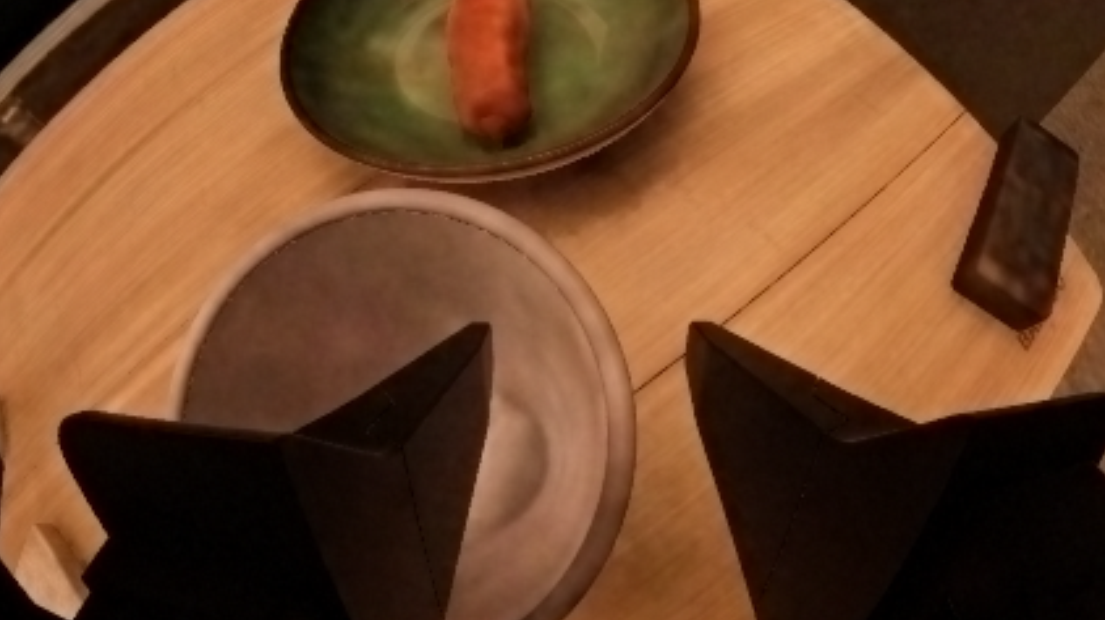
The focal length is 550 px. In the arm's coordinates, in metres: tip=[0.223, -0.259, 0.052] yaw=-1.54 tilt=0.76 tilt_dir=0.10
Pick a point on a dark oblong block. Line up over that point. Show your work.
Dark oblong block: at (1038, 171)
Going straight down, the gripper lands at: (590, 355)
Offset right in the image ≈ 0.244 m
Offset up in the image ≈ 0.104 m
Image right, in the arm's axes = (cos(yaw), sin(yaw)) = (cos(-1.54), sin(-1.54)) = (0.031, -1.000)
Image up, in the arm's axes = (-sin(yaw), cos(yaw)) = (1.000, 0.031)
Move = offset right * image right + offset up * image up = 0.244 * (0.031, -1.000) + 0.104 * (1.000, 0.031) = (0.112, -0.241) m
Goal = tip + move = (0.223, -0.259) + (0.112, -0.241) = (0.335, -0.500) m
Length of the move = sqrt(0.112^2 + (-0.241)^2) = 0.266 m
Lined up already (within 0.02 m)? 0.266 >= 0.02, so no
